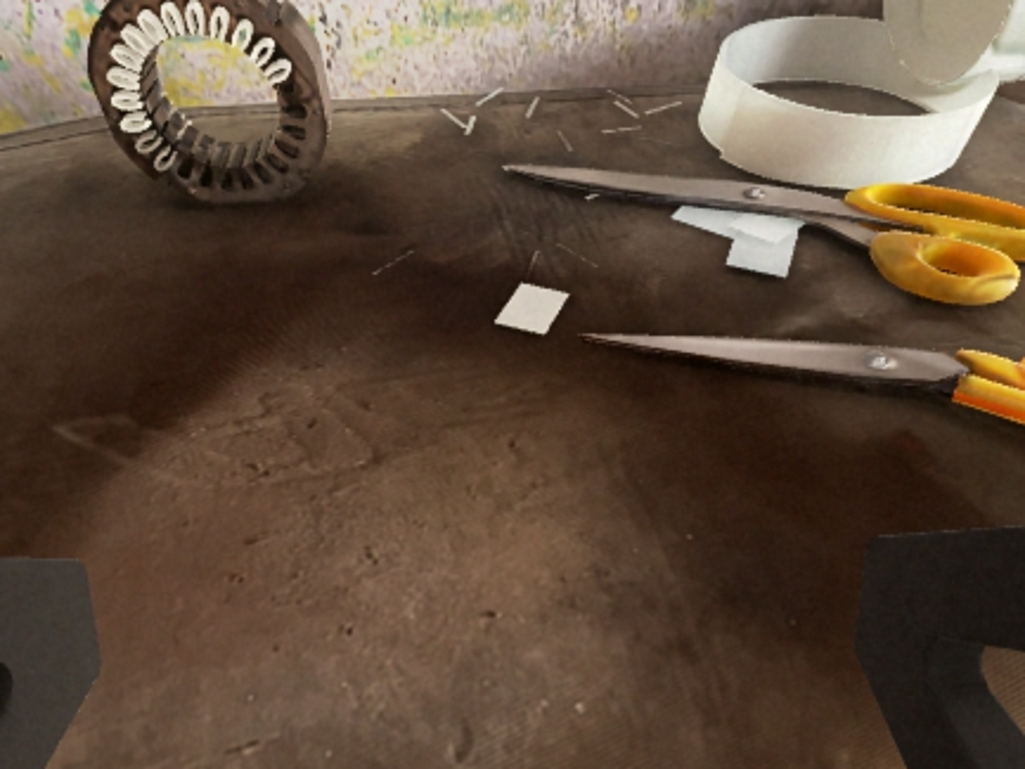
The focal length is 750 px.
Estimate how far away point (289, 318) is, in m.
0.319
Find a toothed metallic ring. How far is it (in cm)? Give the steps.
Location: (129, 117)
Edges: (89, 83), (329, 83)
Size in pixels = 329 - 89 = 240 px
Real size ≈ 10.3 cm
Depth = focal length × real size / size in pixels = 750 × 10.3 / 240 = 32.2 cm
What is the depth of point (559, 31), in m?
0.465
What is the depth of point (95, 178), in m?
0.402
